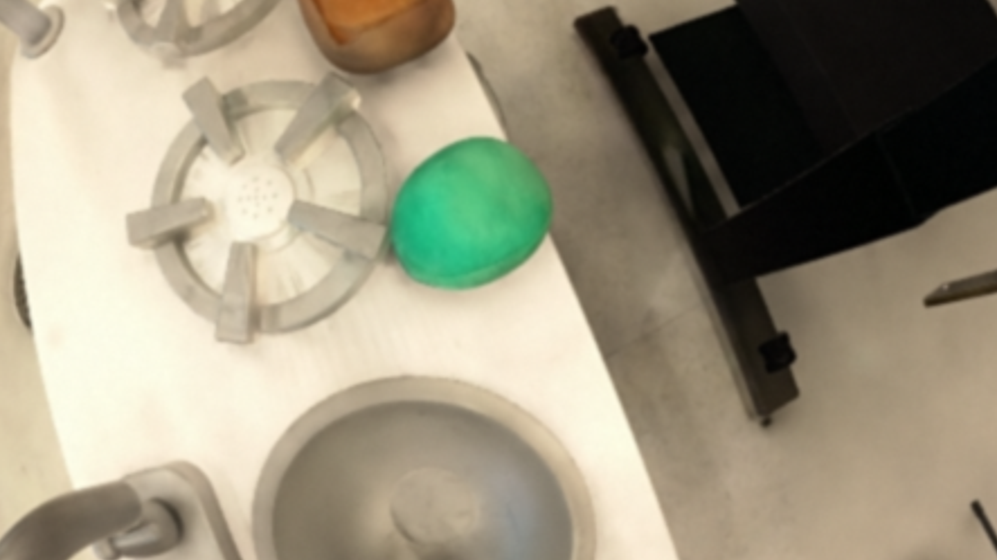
**How wide does the hand have to open to take the green plush toy located at (448, 217)? Roughly is fine.**
Around 7 centimetres.

